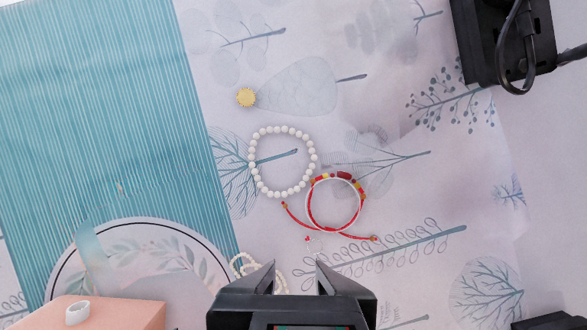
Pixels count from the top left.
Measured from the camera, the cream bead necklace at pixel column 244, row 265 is 21.0 cm away.
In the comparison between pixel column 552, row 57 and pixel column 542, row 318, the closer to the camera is pixel column 552, row 57.
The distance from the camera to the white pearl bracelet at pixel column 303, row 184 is 20.2 cm.
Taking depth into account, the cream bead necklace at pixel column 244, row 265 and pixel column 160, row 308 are 9.8 cm apart.
